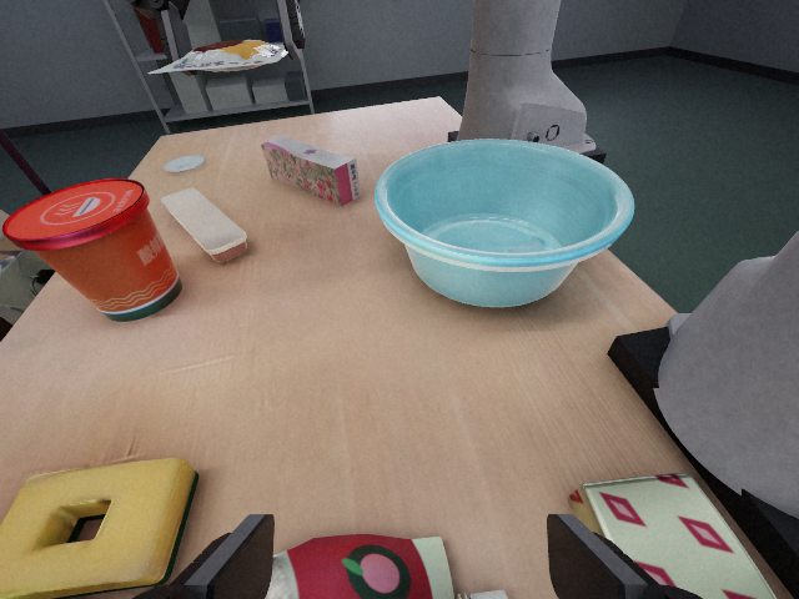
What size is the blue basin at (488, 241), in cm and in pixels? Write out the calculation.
Real size ≈ 20.4 cm
Edges: (383, 222), (630, 222)
Size in pixels = 630 − 383 = 247 px
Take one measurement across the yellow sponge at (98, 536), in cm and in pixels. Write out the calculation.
Real size ≈ 7.4 cm
Edges: (91, 466), (105, 592)
Size in pixels = √((105 − 91)² + (592 − 466)²) = 127 px
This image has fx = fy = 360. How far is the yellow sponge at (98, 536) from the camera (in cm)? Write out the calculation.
Distance from the camera = focal length × real size ÷ size in pixels = 360 × 7.4 ÷ 127 = 21.0 cm
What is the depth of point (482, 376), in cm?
30.4
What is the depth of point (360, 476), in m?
0.250
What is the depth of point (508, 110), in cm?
50.2
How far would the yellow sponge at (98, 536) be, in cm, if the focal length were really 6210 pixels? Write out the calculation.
Distance from the camera = focal length × real size ÷ size in pixels = 6210 × 7.4 ÷ 127 = 361.8 cm
